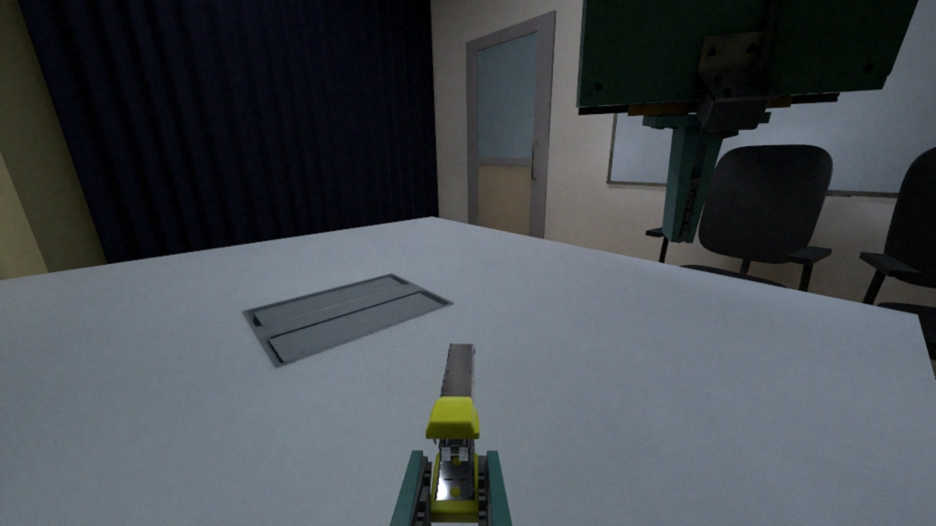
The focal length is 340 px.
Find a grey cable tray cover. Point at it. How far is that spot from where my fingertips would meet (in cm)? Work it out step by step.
Where the fingertips would meet: at (455, 479), depth ~ 13.0 cm
Grey cable tray cover: at (263, 330), depth ~ 71.3 cm
Forward = object depth - fingertip depth = 71.3 - 13.0 = 58.3 cm
Right of the fingertips ~ -42.1 cm
Down from the fingertips ~ 5.7 cm
Straight-line distance = sqrt(forward**2 + right**2 + down**2) = sqrt(58.3**2 + (-42.1)**2 + 5.7**2) = 72.1 cm
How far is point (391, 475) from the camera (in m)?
0.385
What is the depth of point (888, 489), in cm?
36.2
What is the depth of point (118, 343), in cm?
67.2
